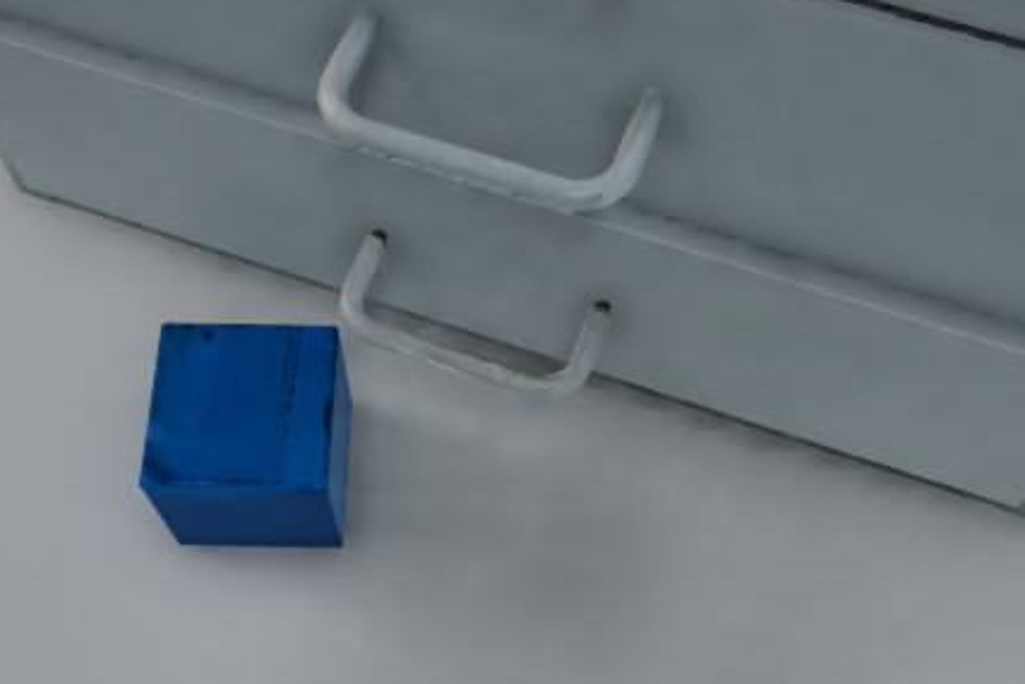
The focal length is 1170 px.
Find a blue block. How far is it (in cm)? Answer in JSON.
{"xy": [238, 414], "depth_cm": 30.4}
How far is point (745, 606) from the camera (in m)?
0.333
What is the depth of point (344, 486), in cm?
33.9
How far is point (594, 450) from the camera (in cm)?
35.3
